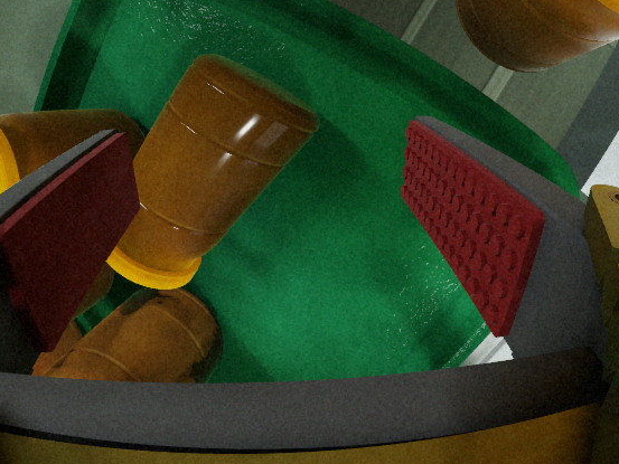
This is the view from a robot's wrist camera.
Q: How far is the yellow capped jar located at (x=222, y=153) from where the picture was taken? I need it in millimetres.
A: Roughly 157 mm
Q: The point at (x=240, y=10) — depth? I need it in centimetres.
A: Roughly 19 cm
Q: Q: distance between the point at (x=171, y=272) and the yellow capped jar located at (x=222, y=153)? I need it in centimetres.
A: Roughly 7 cm
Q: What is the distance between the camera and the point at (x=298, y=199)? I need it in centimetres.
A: Roughly 21 cm
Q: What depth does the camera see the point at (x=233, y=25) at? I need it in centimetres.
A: Roughly 19 cm
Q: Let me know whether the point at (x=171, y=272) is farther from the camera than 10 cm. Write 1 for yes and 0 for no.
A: 1
